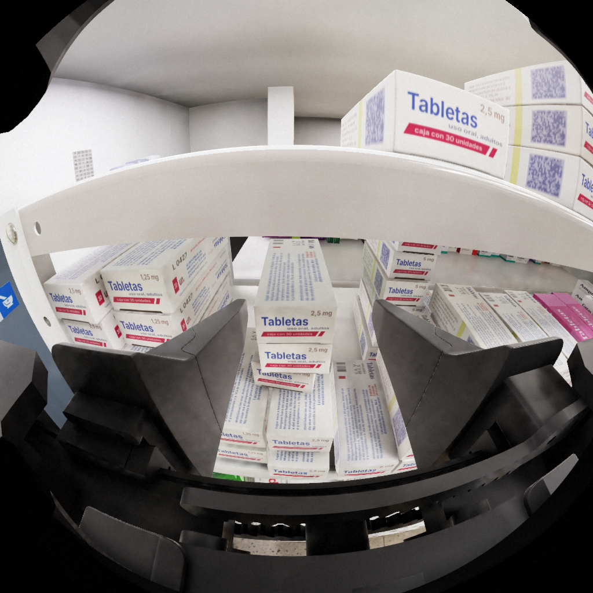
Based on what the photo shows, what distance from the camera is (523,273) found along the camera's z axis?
1.661ft

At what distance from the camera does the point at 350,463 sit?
144 millimetres

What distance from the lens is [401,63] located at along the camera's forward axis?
1.064m

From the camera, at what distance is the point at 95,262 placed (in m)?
0.116

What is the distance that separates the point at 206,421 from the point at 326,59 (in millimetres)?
2040

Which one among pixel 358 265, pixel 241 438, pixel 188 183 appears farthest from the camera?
pixel 358 265

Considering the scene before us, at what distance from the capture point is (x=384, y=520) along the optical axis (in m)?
0.038

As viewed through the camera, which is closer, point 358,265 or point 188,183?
point 188,183

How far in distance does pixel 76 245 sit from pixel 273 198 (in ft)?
0.257

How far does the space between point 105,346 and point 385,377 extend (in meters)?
0.212

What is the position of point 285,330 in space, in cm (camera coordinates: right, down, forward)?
(-0.6, 1.8, 13.3)

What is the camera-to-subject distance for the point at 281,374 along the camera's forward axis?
162 mm

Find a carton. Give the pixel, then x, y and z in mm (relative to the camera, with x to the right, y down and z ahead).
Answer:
(290,418), at (-4, 81, 151)

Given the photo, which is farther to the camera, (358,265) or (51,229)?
(358,265)

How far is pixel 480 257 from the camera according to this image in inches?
22.75

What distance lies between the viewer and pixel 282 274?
156mm

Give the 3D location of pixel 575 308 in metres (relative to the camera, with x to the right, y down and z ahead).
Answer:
(0.384, 0.016, 0.188)

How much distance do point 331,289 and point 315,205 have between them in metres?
0.081
